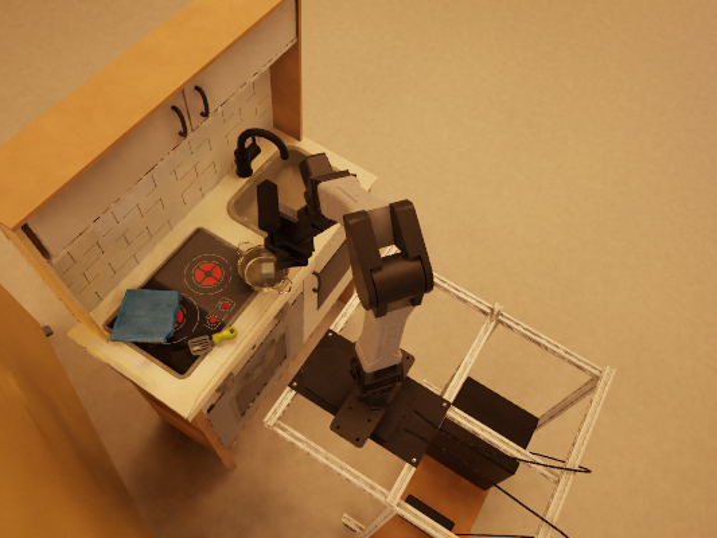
The spatula @ x=215, y=340 is how far from the camera in metres? A rough figure will do.
Answer:
1.1 metres
What's the distance from my viewpoint to the blue cloth @ x=159, y=312 in metres? A rough figure will do.
Answer:
1.1 metres
Going by depth from the camera, is the surface at x=445, y=525 the nearer one relative to the toy oven door @ x=260, y=366?
Answer:
no
Measure the straight-line distance from the toy oven door @ x=260, y=366 to the spatula @ x=215, y=340. Give it in metres. A rough figure will do.
Answer:
0.2 metres
The surface at x=335, y=30 is how far from the camera in metres? A rough figure will do.
Answer:
2.6 metres
Please give distance of the surface at x=408, y=66 from the blue cloth @ x=159, y=312. Give it in metres. A rough figure will do.
Answer:
1.8 metres
